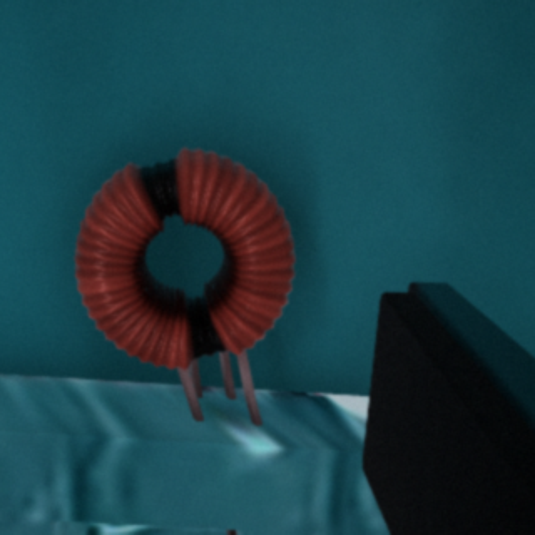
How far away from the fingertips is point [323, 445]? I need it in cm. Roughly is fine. 4 centimetres
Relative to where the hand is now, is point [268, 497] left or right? right
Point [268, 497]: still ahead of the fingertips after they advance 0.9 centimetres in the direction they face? yes
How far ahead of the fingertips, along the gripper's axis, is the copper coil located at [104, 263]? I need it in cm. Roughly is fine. 2 centimetres
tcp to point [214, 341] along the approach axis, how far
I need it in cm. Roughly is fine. 2 centimetres
